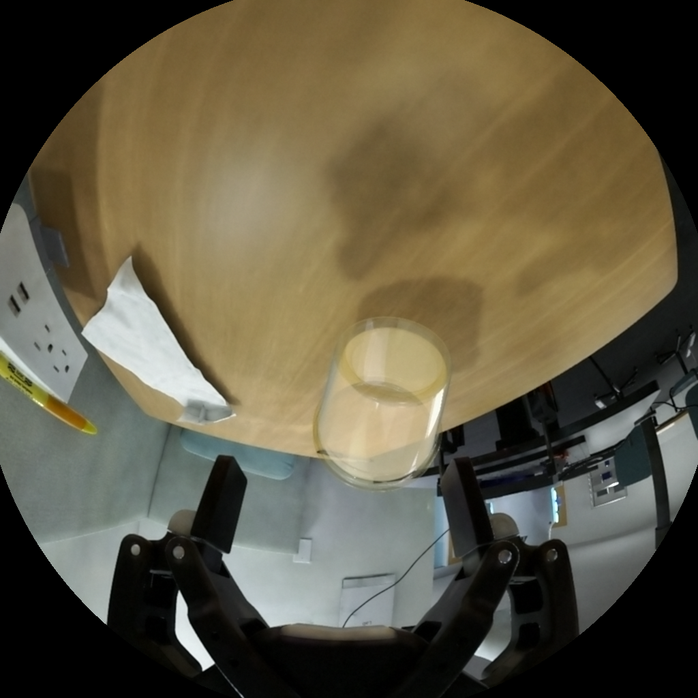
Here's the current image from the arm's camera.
Q1. Is it point x=577, y=239 or point x=214, y=350 that's closer to the camera?
A1. point x=577, y=239

Q2. Tell me how far into the scene the yellow pen located at x=88, y=428 sits, measured from the camera.
A2. roughly 4.7 inches

Q3. quick check: point x=470, y=255 or the white cloth located at x=134, y=313 closer to cam?
A3. point x=470, y=255

Q4. Does point x=302, y=243 fall at a range of less than 2 inches from the camera?
A4. no

